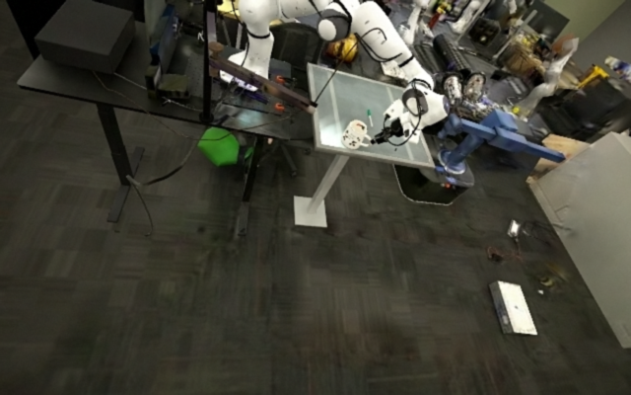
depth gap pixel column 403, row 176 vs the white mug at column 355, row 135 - 1.54 m
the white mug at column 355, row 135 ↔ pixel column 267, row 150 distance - 1.34 m
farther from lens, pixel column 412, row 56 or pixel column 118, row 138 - pixel column 118, row 138
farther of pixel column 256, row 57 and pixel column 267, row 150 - pixel column 267, row 150
